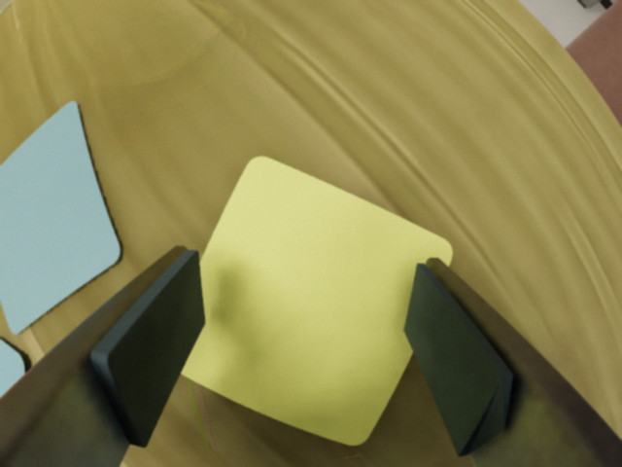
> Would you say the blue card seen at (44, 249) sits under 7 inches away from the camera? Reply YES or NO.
YES
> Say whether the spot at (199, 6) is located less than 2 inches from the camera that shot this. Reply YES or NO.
NO
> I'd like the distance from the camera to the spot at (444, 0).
~4.5 inches
